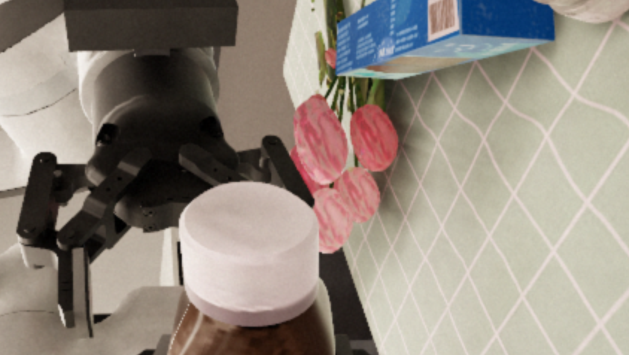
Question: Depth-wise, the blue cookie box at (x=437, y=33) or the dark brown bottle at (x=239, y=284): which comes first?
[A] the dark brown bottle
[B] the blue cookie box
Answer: [A]

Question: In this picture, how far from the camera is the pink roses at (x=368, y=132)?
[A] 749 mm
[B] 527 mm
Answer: [B]

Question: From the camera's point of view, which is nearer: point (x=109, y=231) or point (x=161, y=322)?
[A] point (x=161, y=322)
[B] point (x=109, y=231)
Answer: [B]

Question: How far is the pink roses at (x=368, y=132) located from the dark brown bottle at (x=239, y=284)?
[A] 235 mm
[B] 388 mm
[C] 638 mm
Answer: [B]

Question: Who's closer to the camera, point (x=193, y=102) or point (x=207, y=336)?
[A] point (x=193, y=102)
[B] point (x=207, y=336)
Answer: [B]

